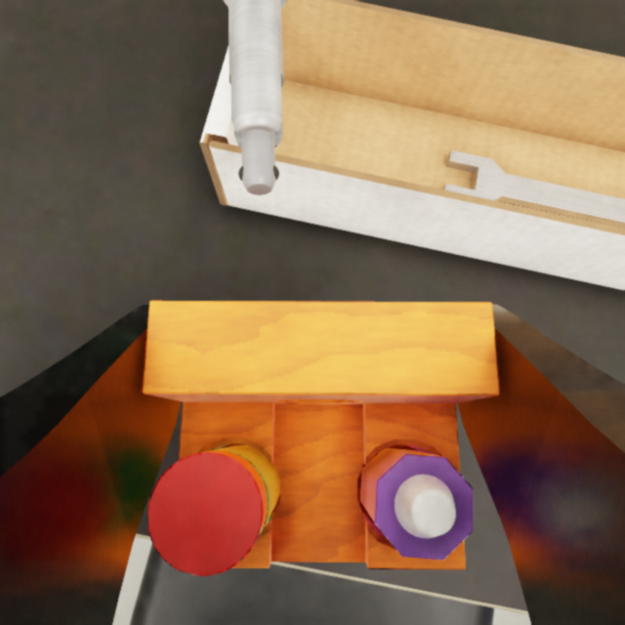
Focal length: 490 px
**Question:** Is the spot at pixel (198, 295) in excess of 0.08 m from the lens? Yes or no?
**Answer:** yes

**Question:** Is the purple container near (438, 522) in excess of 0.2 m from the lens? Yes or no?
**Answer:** no

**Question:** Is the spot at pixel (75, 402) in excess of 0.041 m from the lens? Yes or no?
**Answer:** yes

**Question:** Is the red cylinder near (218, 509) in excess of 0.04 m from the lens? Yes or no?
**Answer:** yes

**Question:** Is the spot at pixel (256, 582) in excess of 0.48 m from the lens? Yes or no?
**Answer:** yes

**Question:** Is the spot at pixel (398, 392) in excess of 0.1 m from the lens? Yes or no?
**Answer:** no

